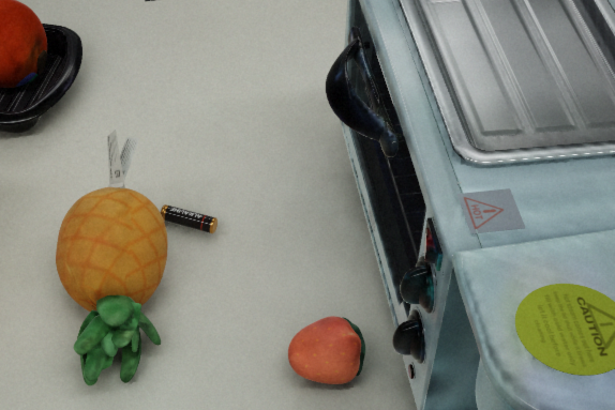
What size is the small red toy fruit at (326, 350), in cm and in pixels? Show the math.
Actual size ≈ 5.6 cm
Edge pixels: (288, 350), (365, 350)
Size in the image = 365 - 288 = 77 px
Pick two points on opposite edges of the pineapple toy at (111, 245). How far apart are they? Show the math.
Actual size ≈ 18.4 cm
Edge pixels: (111, 133), (111, 363)
Size in the image = 363 - 133 = 230 px
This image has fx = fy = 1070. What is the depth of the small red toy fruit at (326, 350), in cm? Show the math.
Distance = focal length * actual size / size in the image = 1070 * 5.6 / 77 = 77.8 cm
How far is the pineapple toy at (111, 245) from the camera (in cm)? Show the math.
Distance = focal length * actual size / size in the image = 1070 * 18.4 / 230 = 85.6 cm
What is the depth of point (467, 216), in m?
0.635
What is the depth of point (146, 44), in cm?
109.7
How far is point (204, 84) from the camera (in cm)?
104.9
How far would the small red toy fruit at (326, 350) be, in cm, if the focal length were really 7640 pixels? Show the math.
Distance = focal length * actual size / size in the image = 7640 * 5.6 / 77 = 555.6 cm
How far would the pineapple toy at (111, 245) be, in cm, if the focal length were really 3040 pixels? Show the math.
Distance = focal length * actual size / size in the image = 3040 * 18.4 / 230 = 243.2 cm
